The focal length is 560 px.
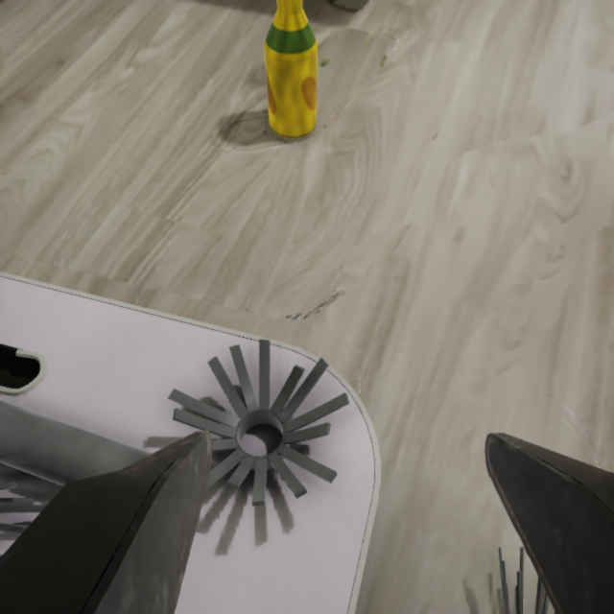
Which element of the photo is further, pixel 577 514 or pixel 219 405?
pixel 219 405

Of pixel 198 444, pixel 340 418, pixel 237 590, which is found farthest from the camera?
pixel 340 418

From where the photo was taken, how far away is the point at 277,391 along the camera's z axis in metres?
0.24

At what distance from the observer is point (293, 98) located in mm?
639

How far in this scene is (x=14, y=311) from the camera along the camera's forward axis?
26.8cm

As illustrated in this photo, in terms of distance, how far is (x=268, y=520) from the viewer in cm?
21.5

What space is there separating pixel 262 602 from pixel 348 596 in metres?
0.03

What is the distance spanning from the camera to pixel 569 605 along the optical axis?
0.237 feet

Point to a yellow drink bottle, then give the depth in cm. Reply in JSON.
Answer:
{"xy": [283, 69], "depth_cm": 61.0}

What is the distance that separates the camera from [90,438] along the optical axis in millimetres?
213

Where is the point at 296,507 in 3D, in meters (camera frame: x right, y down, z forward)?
(-0.004, 0.079, 0.218)

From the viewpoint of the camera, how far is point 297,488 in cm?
19.5

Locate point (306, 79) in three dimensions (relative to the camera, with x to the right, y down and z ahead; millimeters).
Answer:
(-1, -256, 625)

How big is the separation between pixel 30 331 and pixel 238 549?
14.2 cm

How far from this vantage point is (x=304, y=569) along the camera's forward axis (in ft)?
0.68

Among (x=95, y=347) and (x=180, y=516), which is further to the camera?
(x=95, y=347)

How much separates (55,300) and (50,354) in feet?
0.10

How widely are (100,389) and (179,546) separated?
7.16 inches
